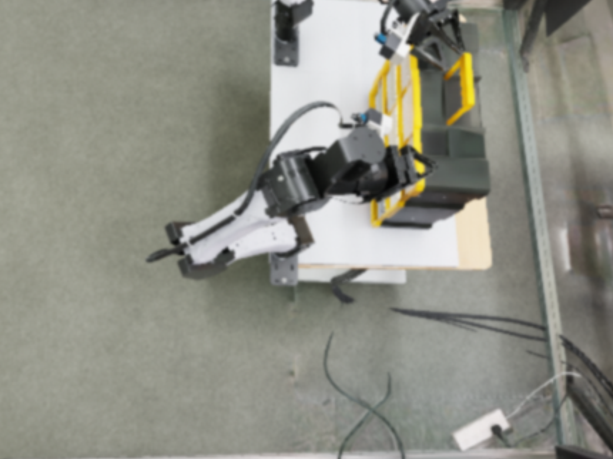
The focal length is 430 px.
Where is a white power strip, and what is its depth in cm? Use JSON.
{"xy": [481, 429], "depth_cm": 164.1}
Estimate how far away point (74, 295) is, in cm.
162.2
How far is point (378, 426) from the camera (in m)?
1.63
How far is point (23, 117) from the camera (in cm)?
174.9
